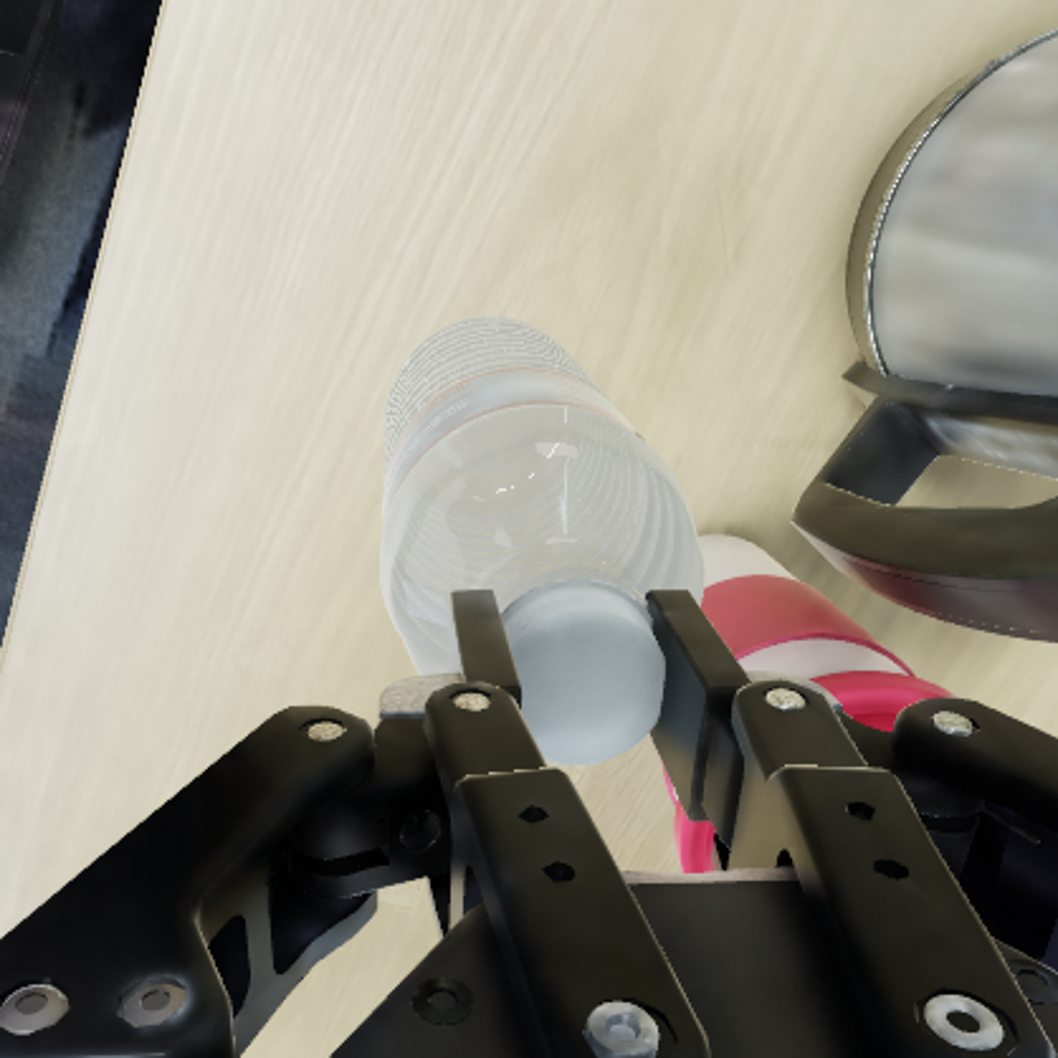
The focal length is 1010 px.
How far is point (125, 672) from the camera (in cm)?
45.1
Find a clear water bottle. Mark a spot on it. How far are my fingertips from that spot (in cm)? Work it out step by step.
Where the fingertips would meet: pixel (566, 639), depth ≈ 17.2 cm
Clear water bottle: pixel (532, 464), depth ≈ 17.9 cm
Ahead = object depth - fingertip depth = 17.9 - 17.2 = 0.7 cm
Right of the fingertips ≈ -0.5 cm
Down from the fingertips ≈ -3.1 cm
Total distance = sqrt(ahead^2 + right^2 + down^2) = sqrt(0.7^2 + (-0.5)^2 + (-3.1)^2) = 3.2 cm
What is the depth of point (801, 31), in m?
0.346
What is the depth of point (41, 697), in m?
0.456
